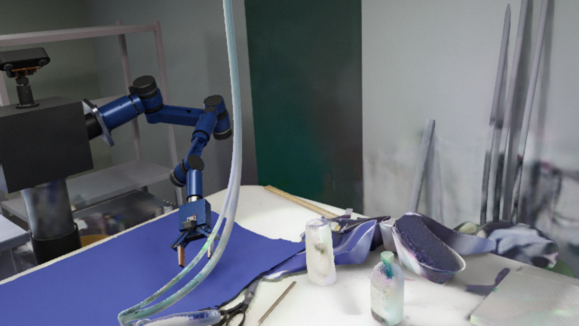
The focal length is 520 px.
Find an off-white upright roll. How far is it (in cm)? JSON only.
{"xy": [325, 268], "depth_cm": 142.6}
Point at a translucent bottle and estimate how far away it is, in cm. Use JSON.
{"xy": [388, 300], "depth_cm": 123.0}
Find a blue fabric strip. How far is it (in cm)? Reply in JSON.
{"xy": [352, 246], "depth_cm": 151.2}
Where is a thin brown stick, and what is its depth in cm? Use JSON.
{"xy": [274, 304], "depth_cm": 136.0}
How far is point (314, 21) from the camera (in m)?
2.967
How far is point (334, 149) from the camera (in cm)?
312.3
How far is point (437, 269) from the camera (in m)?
1.411
